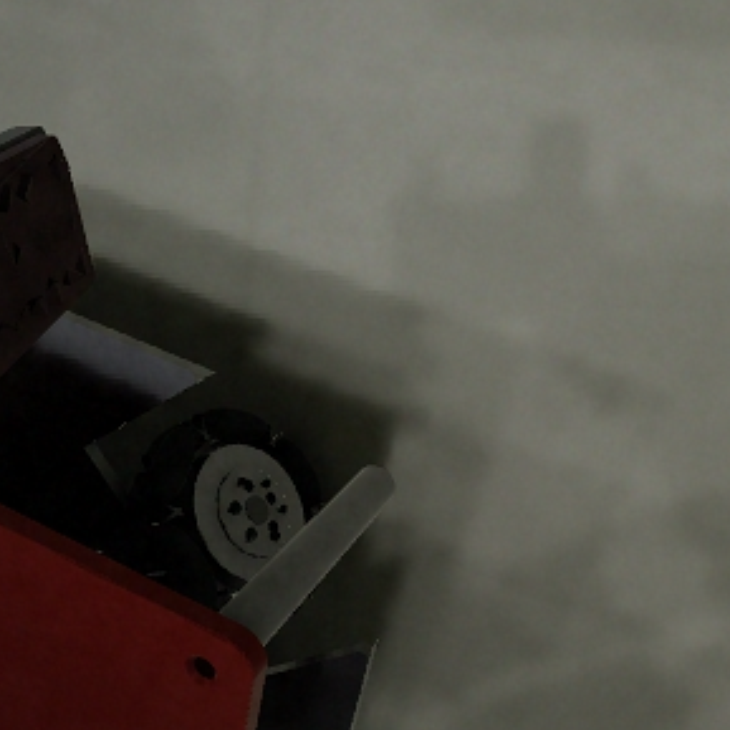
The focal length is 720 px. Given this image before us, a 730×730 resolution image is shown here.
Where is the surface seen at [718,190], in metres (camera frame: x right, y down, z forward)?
(0.181, -0.089, 0.356)

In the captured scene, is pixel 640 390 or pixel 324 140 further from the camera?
pixel 324 140

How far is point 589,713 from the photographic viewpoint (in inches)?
19.36

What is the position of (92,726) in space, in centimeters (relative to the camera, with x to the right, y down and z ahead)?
(-10.2, 13.7, 27.8)

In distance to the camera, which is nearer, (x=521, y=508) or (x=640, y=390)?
(x=640, y=390)

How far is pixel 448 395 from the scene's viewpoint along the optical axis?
46.2cm

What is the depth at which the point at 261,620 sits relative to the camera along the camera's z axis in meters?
0.25

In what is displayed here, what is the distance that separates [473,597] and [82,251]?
458 millimetres

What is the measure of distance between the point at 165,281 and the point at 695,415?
368 mm

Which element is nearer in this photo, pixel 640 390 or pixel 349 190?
pixel 640 390

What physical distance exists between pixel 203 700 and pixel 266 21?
0.37 meters

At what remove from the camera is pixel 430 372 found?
0.46 metres

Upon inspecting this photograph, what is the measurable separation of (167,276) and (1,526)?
29.8 centimetres

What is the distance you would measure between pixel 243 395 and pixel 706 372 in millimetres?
316

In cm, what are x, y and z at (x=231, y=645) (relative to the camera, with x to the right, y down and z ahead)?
(-4.1, 8.8, 22.8)

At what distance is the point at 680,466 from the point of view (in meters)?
0.41

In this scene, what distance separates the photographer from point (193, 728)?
0.824 ft

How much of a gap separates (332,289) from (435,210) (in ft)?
0.29

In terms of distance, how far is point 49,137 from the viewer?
9.3 cm

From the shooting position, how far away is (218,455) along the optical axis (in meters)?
0.46

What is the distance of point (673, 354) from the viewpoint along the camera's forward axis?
0.39 meters
